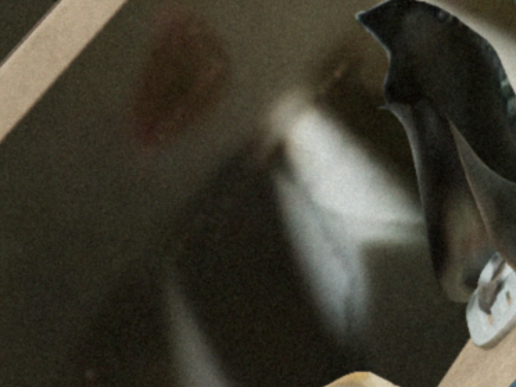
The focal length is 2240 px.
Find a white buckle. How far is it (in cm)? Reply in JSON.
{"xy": [490, 297], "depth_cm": 103.4}
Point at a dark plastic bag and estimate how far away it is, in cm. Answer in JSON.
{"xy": [437, 83], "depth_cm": 106.3}
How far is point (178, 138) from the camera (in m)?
1.15
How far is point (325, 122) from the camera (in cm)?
119.5
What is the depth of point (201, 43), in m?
1.17
